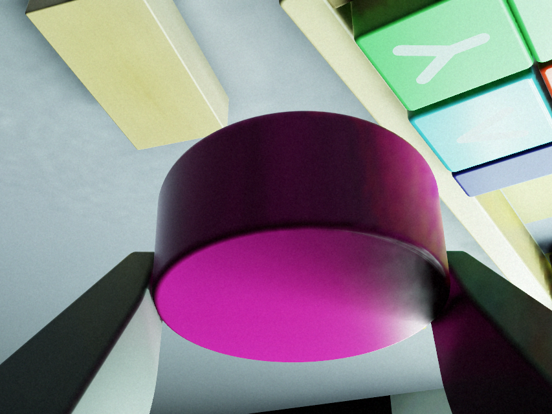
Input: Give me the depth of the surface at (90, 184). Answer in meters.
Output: 0.253
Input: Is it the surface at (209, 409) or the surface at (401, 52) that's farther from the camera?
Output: surface at (209, 409)
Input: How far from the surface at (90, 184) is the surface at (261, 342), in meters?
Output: 0.159
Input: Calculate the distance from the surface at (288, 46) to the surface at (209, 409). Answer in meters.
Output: 0.398
